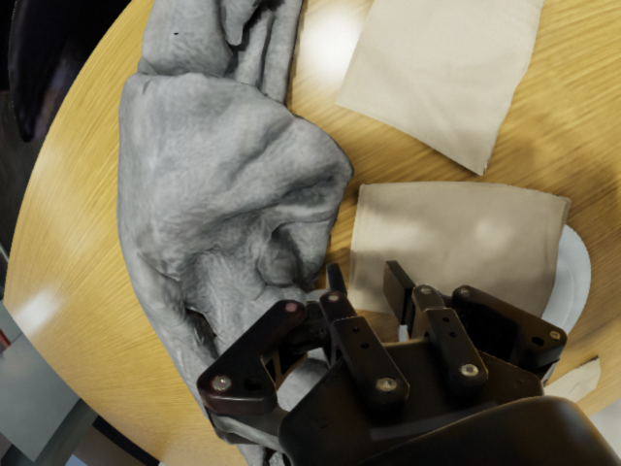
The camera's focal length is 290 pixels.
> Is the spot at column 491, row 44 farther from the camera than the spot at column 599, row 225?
No
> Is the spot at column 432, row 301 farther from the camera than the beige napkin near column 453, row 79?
No
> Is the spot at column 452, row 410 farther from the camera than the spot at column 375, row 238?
No
